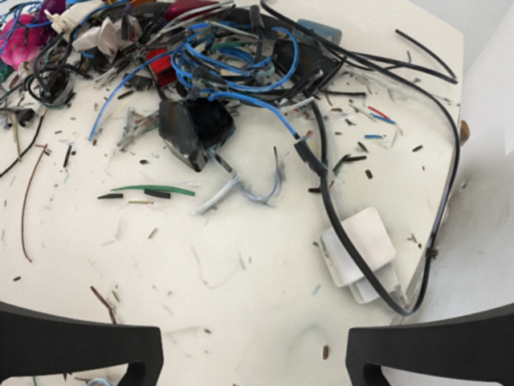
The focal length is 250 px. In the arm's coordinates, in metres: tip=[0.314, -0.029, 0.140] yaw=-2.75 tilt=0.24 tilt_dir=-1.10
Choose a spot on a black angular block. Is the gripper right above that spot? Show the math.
Black angular block: pixel (179, 132)
Spot straight below the gripper: (258, 319)
Error right in the picture ≈ -0.054 m
Error up in the picture ≈ 0.123 m
Picture right, in the arm's axes = (cos(yaw), sin(yaw)) = (cos(-2.75), sin(-2.75)) = (-0.924, -0.382)
Picture up, in the arm's axes = (-sin(yaw), cos(yaw)) = (0.382, -0.924)
Move = error right × picture right + error up × picture up = -0.054 × (-0.924, -0.382) + 0.123 × (0.382, -0.924) = (0.097, -0.093) m
Target = tip + move = (0.314, -0.029) + (0.097, -0.093) = (0.411, -0.122) m
Distance to move = √(0.097² + (-0.093)²) = 0.134 m
Lined up (within 0.02 m)? 0.134 ≥ 0.02, so no
